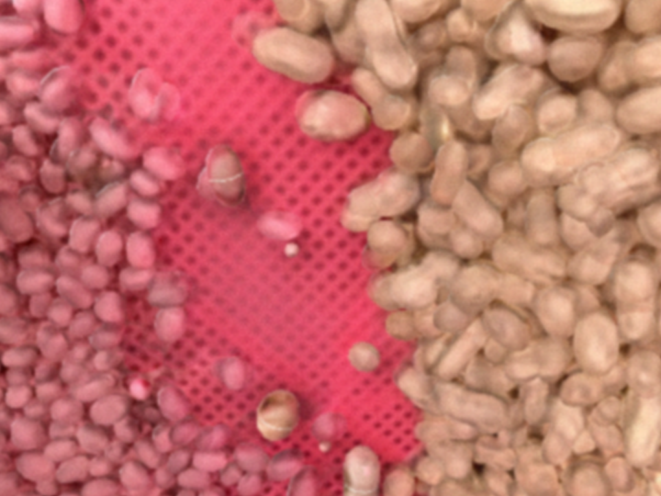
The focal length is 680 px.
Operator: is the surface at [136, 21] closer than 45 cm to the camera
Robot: yes
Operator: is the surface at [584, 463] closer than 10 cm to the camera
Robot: no
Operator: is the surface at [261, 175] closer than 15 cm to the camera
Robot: no
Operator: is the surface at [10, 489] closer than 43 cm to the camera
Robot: yes
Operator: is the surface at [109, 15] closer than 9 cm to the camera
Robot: no
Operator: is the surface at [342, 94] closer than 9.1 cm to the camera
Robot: no
